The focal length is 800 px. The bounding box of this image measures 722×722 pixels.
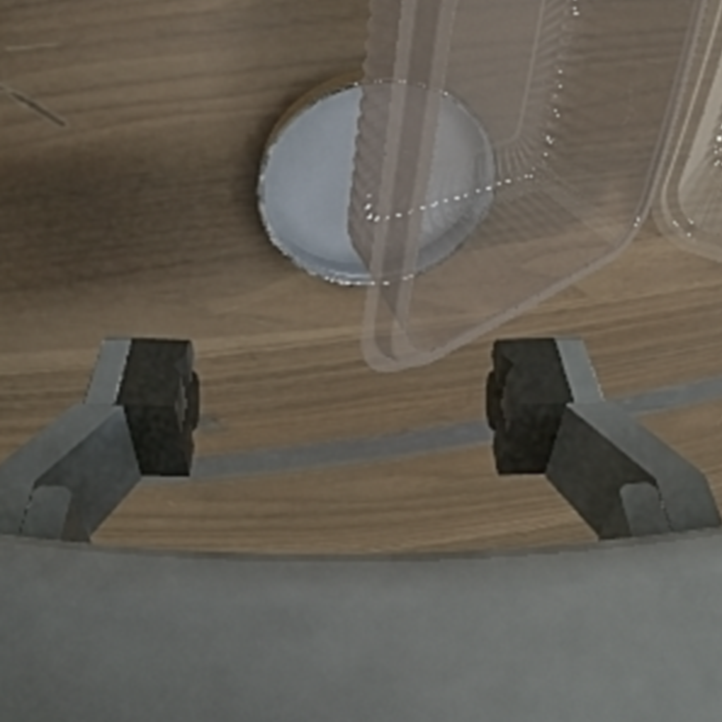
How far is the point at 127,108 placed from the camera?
25.4 centimetres

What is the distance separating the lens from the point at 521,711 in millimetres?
76

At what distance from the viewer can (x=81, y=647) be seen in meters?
0.08

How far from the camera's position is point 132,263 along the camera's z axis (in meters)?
0.30

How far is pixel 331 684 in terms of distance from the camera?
0.08 m

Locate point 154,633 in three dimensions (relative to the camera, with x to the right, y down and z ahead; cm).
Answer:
(-2.2, 3.0, 8.1)

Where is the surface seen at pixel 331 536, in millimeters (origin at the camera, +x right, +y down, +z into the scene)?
(-16, 98, 442)

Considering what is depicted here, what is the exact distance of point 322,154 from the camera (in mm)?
276

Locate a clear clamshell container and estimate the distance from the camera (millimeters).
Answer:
(494, 193), 278 millimeters

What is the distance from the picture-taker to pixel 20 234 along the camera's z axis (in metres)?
0.28

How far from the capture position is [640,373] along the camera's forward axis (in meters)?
0.39

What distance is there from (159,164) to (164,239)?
0.03 m
